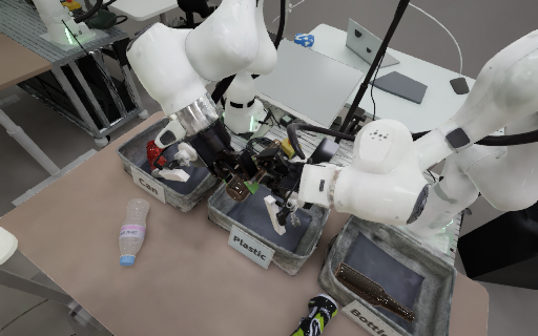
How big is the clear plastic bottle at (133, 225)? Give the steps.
Real size ≈ 14.5 cm
Edge pixels: (128, 255), (139, 198)
Size in pixels = √((139 - 128)² + (255 - 198)²) = 58 px
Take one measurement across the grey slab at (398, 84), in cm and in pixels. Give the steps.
Real size ≈ 24.7 cm
Edge pixels: (379, 77), (424, 94)
Size in pixels = √((424 - 379)² + (94 - 77)²) = 48 px
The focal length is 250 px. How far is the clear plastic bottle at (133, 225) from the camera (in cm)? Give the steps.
Depth = focal length × real size / size in pixels = 250 × 14.5 / 58 = 62.5 cm
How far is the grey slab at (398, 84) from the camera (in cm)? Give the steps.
Depth = focal length × real size / size in pixels = 250 × 24.7 / 48 = 128.6 cm
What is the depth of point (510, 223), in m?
1.36
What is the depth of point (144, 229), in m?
0.66
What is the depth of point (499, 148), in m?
0.64
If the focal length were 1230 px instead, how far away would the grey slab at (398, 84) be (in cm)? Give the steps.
Depth = focal length × real size / size in pixels = 1230 × 24.7 / 48 = 632.9 cm
